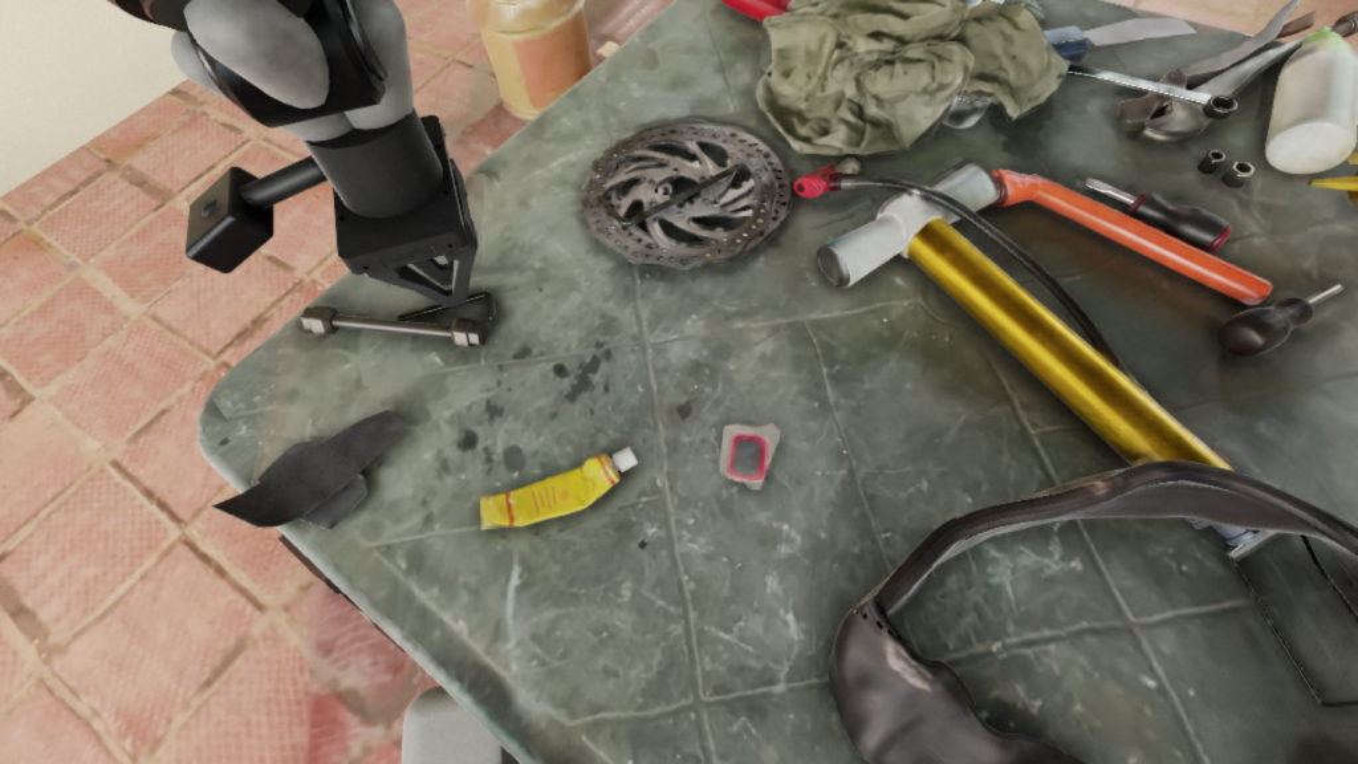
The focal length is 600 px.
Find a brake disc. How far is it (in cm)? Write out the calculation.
Pixel: (642, 191)
Edges: (583, 187), (773, 207)
Apparent size = sqrt((773 - 583)^2 + (207 - 187)^2) = 191 px
Physical size ≈ 15.3 cm
Depth = focal length * physical size / apparent size = 600 * 15.3 / 191 = 48.1 cm
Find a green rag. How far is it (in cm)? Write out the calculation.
Pixel: (861, 93)
Edges: (761, 78), (1063, 78)
Apparent size = 1063 - 761 = 302 px
Physical size ≈ 24.9 cm
Depth = focal length * physical size / apparent size = 600 * 24.9 / 302 = 49.5 cm
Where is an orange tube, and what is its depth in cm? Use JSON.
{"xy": [1226, 273], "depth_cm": 40.0}
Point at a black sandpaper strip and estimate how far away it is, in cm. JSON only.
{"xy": [316, 482], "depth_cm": 37.1}
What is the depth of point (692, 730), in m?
0.300
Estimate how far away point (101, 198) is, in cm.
162.6
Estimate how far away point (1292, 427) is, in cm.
36.1
